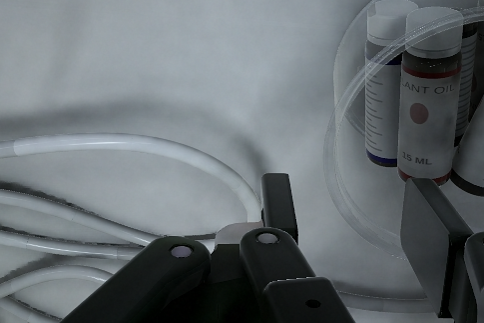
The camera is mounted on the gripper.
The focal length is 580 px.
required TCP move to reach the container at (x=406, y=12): 3.4 cm to the right, 4.6 cm up, 7.6 cm forward
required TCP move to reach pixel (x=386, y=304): 5.8 cm to the right, 14.0 cm down, 15.1 cm forward
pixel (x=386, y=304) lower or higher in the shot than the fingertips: lower
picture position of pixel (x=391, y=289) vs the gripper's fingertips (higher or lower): lower
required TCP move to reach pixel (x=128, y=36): 8.7 cm to the left, 2.8 cm up, 12.8 cm forward
